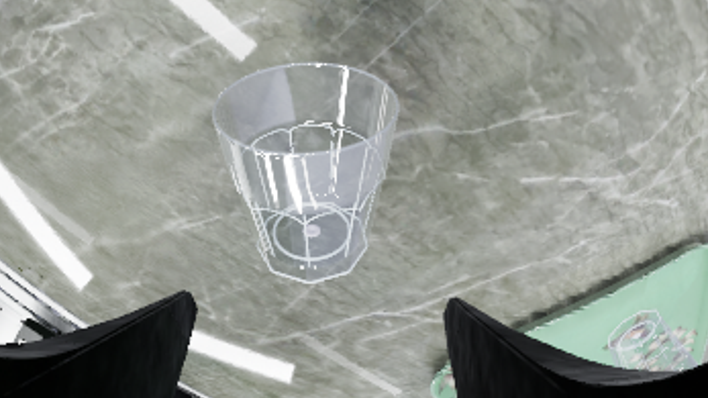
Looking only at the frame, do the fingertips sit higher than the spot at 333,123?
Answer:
Nope.
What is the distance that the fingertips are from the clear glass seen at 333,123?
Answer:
123 mm.
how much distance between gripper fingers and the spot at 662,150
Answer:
Around 269 mm, I'd say.
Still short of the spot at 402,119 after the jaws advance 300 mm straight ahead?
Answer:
nope
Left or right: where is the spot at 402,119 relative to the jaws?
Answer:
It's right for the spot at 402,119.
